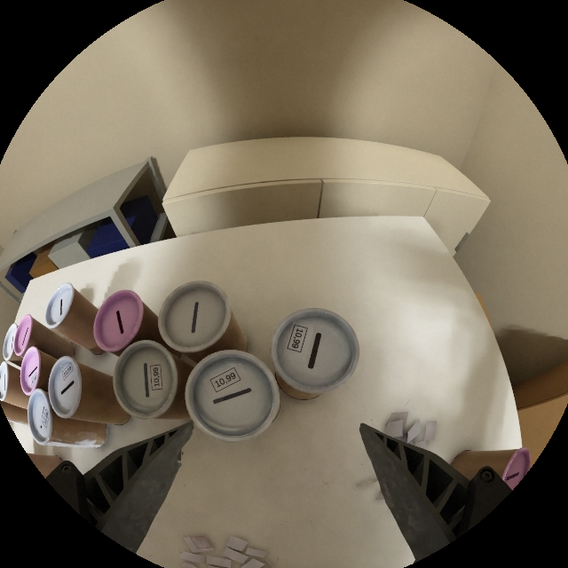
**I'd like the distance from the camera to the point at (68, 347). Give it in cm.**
22.4

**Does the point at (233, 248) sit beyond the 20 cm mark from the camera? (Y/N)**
Y.

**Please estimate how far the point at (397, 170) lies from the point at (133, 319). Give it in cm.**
86.5

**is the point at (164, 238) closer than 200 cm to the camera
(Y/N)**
Y.

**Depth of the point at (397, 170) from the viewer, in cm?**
63.5

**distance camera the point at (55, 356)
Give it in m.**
0.186

